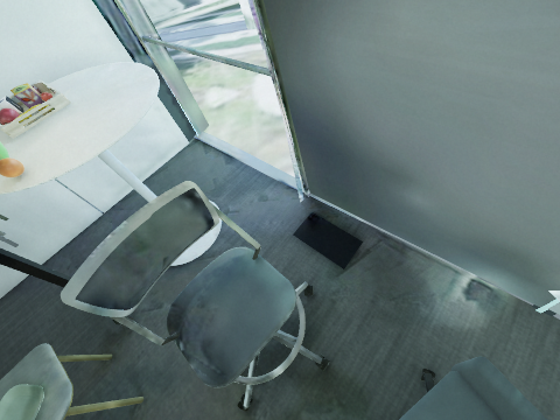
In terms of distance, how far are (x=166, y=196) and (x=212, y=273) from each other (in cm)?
42.9

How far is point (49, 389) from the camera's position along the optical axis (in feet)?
4.119

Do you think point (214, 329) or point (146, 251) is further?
point (214, 329)

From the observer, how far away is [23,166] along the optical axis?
1.122m

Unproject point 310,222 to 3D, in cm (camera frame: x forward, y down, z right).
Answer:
(193.6, 9.1, 22.8)

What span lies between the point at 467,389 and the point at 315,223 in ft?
4.047

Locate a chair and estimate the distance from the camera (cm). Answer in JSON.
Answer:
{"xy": [137, 258], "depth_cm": 96.0}

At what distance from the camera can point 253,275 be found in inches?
46.02

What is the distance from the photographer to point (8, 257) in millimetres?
1402

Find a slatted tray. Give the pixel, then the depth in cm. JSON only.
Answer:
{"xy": [35, 117], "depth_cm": 133.3}

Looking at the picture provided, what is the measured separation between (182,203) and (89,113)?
28.53 inches

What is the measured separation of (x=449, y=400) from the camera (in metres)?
0.861

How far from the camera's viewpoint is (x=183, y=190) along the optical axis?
974mm

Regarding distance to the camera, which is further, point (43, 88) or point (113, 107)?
point (43, 88)

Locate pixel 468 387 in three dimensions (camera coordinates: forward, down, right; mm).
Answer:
(866, 609, 644)

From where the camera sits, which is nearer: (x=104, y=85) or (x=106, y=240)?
(x=106, y=240)

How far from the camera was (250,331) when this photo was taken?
104.0cm

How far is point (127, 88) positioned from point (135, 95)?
4.20 inches

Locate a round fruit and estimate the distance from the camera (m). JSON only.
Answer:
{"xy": [7, 165], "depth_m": 1.071}

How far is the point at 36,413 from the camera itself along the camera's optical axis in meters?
1.185
